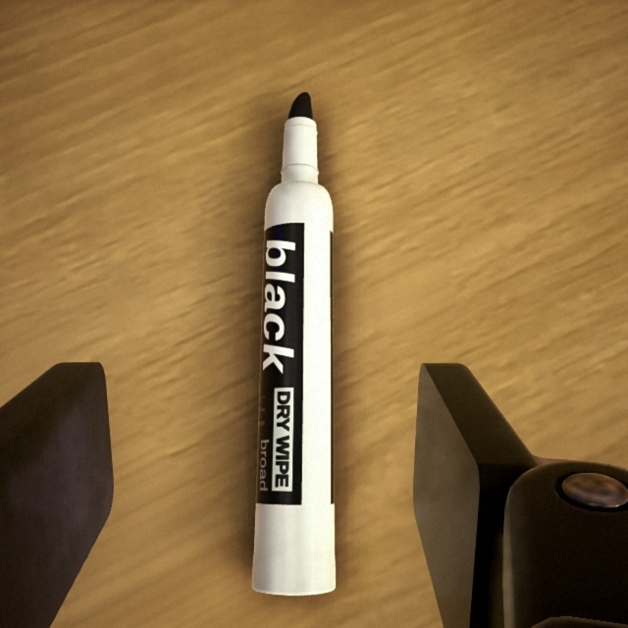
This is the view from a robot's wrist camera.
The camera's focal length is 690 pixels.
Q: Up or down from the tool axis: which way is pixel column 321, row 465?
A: Down.
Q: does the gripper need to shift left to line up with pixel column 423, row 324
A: No.
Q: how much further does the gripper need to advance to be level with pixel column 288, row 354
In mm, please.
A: 57 millimetres.
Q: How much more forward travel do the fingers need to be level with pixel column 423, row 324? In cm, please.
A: 7.7 centimetres.
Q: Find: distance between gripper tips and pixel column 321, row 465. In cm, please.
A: 5.6 centimetres.
